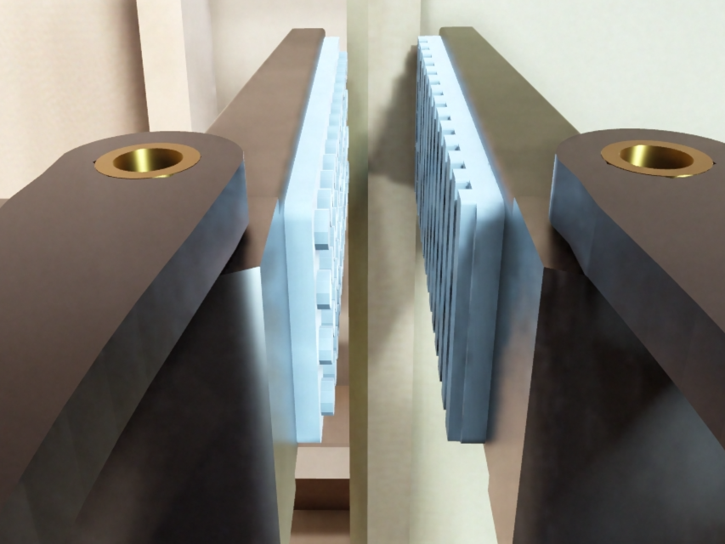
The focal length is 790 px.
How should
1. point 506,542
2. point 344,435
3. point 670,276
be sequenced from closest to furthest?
point 670,276 < point 506,542 < point 344,435

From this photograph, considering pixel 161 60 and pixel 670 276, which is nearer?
pixel 670 276

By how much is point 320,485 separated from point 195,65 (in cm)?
14.9

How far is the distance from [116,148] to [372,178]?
71mm

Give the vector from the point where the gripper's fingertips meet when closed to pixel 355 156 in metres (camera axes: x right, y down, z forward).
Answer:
(-0.004, 0.005, 0.005)

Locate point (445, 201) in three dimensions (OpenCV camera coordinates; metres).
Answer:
(0.007, -0.006, 0.068)

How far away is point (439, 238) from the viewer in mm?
74

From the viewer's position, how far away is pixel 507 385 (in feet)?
0.180

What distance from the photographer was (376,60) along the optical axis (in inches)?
4.35

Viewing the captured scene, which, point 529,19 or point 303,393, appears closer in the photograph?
point 303,393

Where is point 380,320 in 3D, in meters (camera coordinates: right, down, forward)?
(0.003, 0.008, 0.123)

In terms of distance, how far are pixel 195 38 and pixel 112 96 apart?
0.045m

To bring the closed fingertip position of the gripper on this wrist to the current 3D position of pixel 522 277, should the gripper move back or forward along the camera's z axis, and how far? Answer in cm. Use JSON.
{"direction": "back", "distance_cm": 6.2}

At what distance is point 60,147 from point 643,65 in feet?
0.573

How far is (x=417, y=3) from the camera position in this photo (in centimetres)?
10.8

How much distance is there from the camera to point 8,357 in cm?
2.8

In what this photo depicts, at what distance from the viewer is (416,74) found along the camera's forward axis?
111 millimetres

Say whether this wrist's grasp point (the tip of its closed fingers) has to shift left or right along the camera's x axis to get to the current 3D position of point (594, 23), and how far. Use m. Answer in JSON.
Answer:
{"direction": "right", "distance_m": 0.031}

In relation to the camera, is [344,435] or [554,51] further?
[344,435]

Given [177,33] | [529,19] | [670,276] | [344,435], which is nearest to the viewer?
[670,276]

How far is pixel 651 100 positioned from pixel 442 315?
0.066 metres

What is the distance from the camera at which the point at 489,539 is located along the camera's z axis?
14.3 centimetres

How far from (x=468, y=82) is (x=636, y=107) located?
47mm

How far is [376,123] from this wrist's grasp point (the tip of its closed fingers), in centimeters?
0.2

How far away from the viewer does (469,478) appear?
5.49 inches

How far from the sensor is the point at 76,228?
0.037m

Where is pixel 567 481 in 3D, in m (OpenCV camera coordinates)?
(0.013, 0.013, 0.049)
